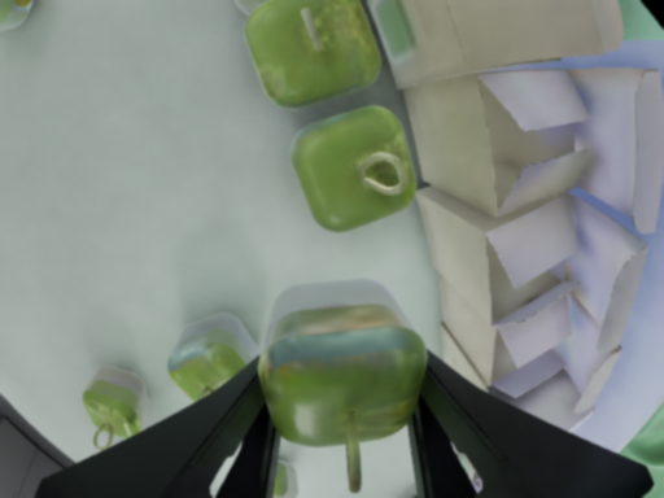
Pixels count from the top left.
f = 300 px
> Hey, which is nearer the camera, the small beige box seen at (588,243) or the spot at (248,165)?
The small beige box seen at (588,243) is nearer the lens.
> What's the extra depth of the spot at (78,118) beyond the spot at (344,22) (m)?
My estimate is 0.028 meters.
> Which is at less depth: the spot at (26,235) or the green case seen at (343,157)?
That would be the green case seen at (343,157).
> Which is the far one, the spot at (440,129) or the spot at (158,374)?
Farther: the spot at (158,374)
